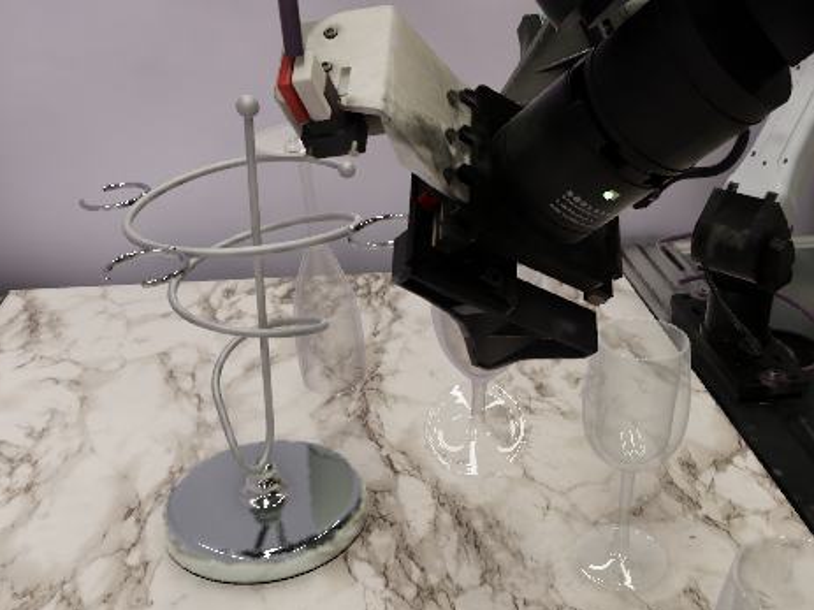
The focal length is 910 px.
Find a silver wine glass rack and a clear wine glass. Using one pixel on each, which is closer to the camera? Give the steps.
Silver wine glass rack: pixel (250, 489), depth ≈ 67.5 cm
Clear wine glass: pixel (649, 387), depth ≈ 55.4 cm
Comparison: 55.4 < 67.5
Closer to the camera: clear wine glass
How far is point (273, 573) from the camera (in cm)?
62.1
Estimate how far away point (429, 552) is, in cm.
65.6
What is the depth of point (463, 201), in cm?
35.0
